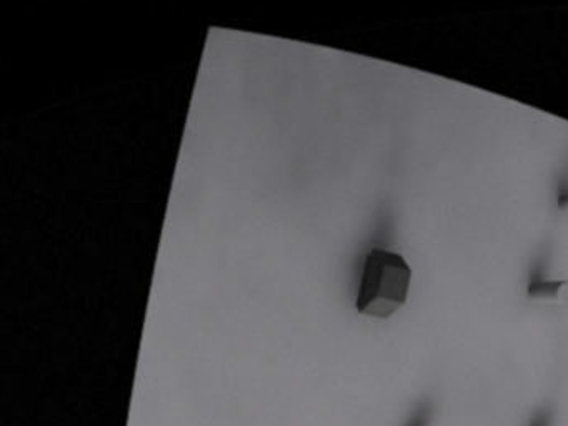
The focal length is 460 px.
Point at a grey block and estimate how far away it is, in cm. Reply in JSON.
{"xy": [387, 287], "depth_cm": 12.7}
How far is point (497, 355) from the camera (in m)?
0.151
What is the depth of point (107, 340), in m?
0.158
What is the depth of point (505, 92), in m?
0.165
